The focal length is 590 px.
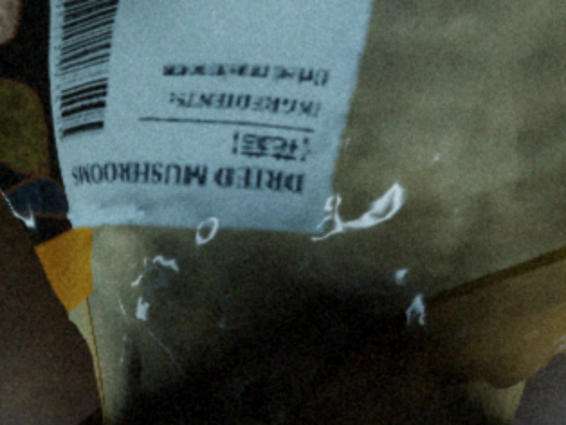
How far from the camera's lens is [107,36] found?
76 millimetres

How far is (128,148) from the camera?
7.0 centimetres

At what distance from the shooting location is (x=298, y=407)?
0.08 metres

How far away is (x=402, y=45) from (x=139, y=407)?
56 millimetres

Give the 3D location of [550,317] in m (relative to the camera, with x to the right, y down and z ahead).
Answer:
(0.032, 0.013, 0.071)

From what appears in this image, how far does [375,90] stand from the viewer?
0.231 ft

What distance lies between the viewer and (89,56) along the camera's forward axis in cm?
7.7

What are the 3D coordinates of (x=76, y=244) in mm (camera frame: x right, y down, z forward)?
(-27, 4, 76)

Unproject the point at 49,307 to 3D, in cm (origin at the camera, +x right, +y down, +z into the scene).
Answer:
(-5.3, 2.1, 13.2)

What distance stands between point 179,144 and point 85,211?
0.59 inches

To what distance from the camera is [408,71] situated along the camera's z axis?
0.07m

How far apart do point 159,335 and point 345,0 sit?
0.05 meters

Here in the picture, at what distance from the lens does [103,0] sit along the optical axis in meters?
0.08

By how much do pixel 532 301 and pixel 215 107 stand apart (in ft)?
0.14

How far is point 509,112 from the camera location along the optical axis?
72 millimetres

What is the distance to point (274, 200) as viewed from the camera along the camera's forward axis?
0.227 feet

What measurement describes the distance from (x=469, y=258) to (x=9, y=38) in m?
0.07
